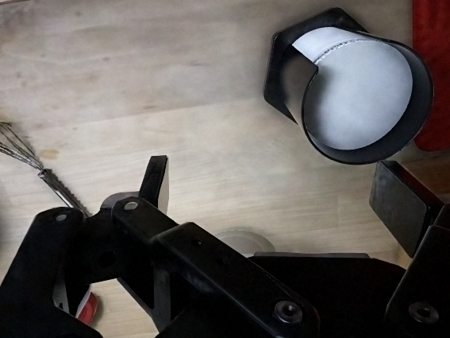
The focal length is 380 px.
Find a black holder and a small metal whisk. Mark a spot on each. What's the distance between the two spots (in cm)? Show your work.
Black holder: at (290, 83), depth ≈ 22.5 cm
Small metal whisk: at (69, 203), depth ≈ 31.4 cm
Difference in the image plane ≈ 18.2 cm
Depth difference = 31.4 - 22.5 = 8.9 cm
Total distance = √(difference in the image plane² + depth difference²) = √(18.2² + 8.9²) = 20.3 cm
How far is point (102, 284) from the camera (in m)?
0.36
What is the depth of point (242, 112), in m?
0.29
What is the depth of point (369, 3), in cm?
26.0
